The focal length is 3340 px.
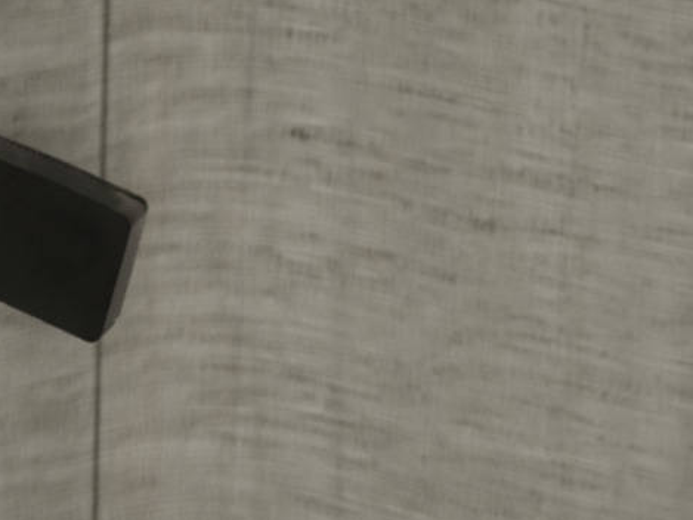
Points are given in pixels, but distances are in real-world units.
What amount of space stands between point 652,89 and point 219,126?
7.3 cm

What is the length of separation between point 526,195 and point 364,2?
40 mm

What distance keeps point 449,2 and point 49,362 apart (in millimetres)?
90

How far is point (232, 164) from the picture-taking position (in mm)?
544

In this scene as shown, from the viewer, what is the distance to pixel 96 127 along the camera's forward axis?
532 millimetres

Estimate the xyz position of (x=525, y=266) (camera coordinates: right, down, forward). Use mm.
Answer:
(29, 1, 534)

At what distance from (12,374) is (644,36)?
11.7 centimetres

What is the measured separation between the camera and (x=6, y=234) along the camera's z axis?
485 millimetres

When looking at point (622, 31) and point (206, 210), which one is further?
point (206, 210)

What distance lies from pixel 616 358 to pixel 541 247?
0.071ft

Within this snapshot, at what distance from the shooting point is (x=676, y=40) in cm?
50.9

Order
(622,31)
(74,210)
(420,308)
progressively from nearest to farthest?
(74,210)
(622,31)
(420,308)

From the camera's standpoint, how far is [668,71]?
0.51m

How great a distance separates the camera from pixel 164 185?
0.54 metres

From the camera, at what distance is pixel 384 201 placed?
1.773ft

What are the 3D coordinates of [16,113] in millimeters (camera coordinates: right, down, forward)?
(-52, -23, 523)

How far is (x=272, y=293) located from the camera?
0.55m

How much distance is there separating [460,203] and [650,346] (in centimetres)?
3.8

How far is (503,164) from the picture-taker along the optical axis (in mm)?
528

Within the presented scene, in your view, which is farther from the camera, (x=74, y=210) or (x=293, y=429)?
(x=293, y=429)

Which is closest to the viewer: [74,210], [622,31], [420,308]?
[74,210]

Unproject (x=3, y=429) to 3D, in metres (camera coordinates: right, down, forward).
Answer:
(-0.056, 0.028, 0.546)

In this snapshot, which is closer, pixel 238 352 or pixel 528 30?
pixel 528 30
